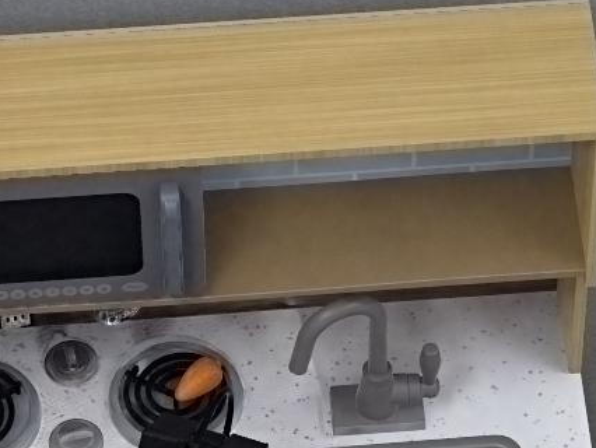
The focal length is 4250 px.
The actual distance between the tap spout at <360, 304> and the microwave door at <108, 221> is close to one foot.
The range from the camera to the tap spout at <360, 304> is thirteen feet.
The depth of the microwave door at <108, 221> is thirteen feet.
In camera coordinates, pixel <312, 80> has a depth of thirteen feet.
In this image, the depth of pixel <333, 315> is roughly thirteen feet.
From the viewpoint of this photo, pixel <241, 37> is thirteen feet away.
